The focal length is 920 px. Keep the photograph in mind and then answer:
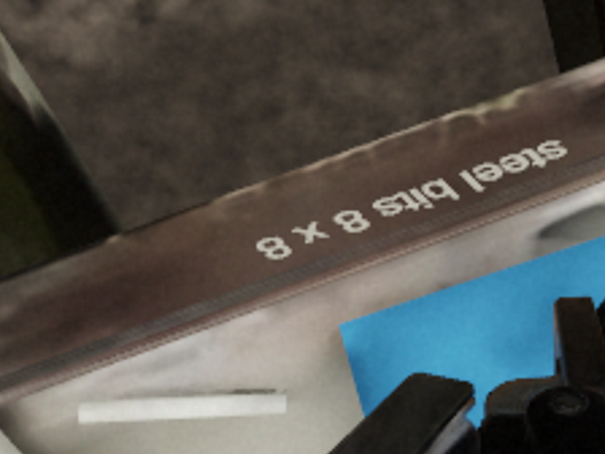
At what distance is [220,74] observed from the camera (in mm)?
641

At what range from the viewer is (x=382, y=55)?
25.36 inches

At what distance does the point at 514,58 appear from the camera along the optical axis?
656mm

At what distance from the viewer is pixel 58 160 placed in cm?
62.3

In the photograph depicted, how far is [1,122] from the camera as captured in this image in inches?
22.05

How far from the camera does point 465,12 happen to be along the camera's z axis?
63.1 centimetres

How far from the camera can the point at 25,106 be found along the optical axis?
0.604 metres

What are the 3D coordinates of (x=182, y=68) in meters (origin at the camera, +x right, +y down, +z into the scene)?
(-0.078, -0.107, 0.636)

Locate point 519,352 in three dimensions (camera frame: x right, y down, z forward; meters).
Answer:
(0.057, 0.033, 0.234)

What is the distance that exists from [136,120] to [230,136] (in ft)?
0.210

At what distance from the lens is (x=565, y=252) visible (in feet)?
0.839

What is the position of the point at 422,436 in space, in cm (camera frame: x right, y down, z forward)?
(1.4, 2.5, 10.9)

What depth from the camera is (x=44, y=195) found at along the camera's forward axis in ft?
1.905
